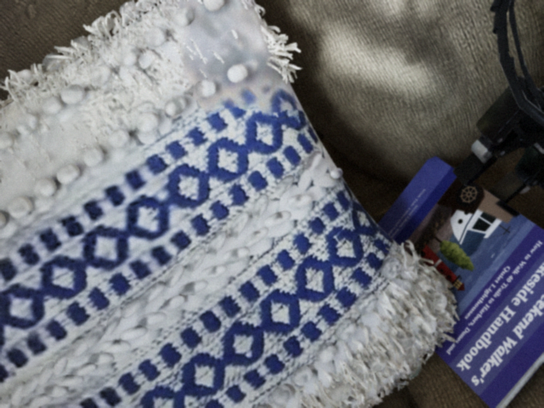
- How far away from the viewer does the spot at pixel (3, 368) sit?
A) 177.0 cm B) 99.6 cm C) 56.1 cm
- C
- Please estimate how far the spot at pixel (238, 81) lies from the spot at pixel (421, 269).
A) 24.6 cm B) 14.1 cm
- A
- I'd like to know the distance between the spot at pixel (180, 14) and the spot at pixel (205, 339).
A) 13.7 cm B) 27.7 cm C) 19.5 cm D) 9.6 cm
- B
- What's the spatial distance between the spot at pixel (3, 368) and the spot at pixel (243, 344)?
A) 32.3 cm B) 50.9 cm C) 20.5 cm D) 13.1 cm
- C
- What's the camera-distance offset of the spot at pixel (376, 34) beyond the spot at pixel (205, 339)?
A) 18.2 cm B) 4.0 cm C) 8.5 cm D) 1.8 cm
- C
